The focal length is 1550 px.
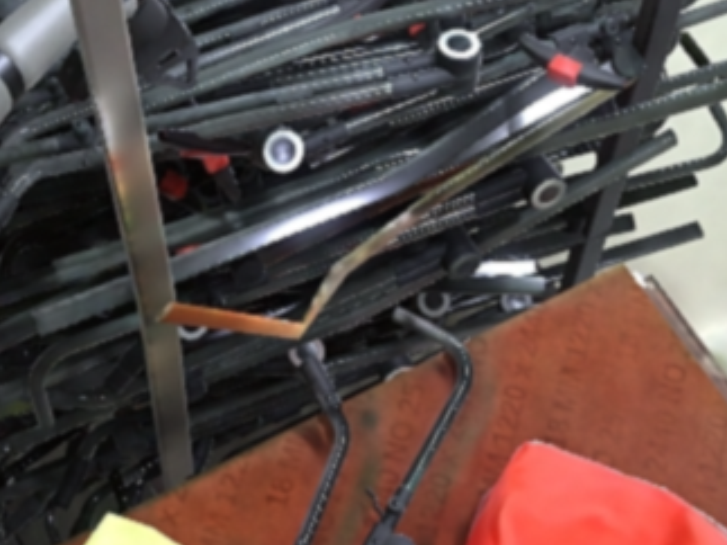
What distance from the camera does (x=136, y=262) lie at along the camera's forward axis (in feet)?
5.310

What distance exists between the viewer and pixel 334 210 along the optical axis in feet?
5.870

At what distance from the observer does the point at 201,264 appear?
5.715ft

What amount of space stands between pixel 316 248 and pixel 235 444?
73.7cm

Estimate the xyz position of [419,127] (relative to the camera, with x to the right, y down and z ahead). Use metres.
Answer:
(0.067, -0.173, 1.866)

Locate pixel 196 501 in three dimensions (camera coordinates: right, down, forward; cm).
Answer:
(-19.8, 27.2, 183.2)

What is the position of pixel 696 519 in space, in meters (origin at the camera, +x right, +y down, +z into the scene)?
(0.365, 0.271, 1.742)

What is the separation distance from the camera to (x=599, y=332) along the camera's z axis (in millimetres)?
1951

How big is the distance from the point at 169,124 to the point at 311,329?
1.411 feet

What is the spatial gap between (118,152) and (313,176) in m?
0.408

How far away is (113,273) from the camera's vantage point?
1782 mm

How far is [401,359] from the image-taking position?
2178mm

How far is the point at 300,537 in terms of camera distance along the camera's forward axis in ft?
5.837

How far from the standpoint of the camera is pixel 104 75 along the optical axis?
1.340m

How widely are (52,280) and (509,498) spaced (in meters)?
0.566

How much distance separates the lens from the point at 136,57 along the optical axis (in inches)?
63.34
